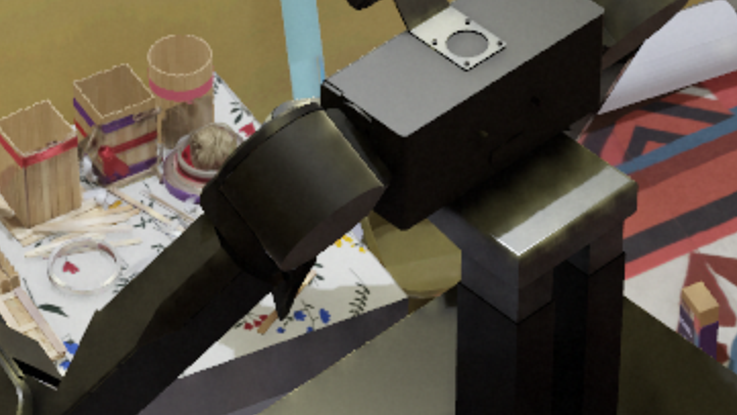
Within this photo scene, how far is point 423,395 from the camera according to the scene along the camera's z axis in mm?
4160

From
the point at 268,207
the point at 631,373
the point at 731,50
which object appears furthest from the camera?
the point at 731,50

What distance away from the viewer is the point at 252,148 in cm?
360.4

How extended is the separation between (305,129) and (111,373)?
29.2cm

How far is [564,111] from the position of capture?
148.87 inches

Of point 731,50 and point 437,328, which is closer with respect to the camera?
point 437,328

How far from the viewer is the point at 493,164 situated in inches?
147.28

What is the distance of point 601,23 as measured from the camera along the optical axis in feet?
12.299

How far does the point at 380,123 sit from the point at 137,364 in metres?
0.316

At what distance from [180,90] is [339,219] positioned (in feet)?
2.813

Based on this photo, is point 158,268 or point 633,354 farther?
point 633,354

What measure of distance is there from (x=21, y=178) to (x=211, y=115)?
255 millimetres

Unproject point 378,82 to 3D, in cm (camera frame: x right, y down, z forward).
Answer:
(0.9, -11.4, 367.1)

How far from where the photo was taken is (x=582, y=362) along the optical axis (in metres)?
3.859

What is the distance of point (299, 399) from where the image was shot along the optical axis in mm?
4156

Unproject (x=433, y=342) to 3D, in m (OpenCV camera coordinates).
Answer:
(0.069, 0.141, 4.218)

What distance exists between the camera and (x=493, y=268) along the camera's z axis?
3.707m
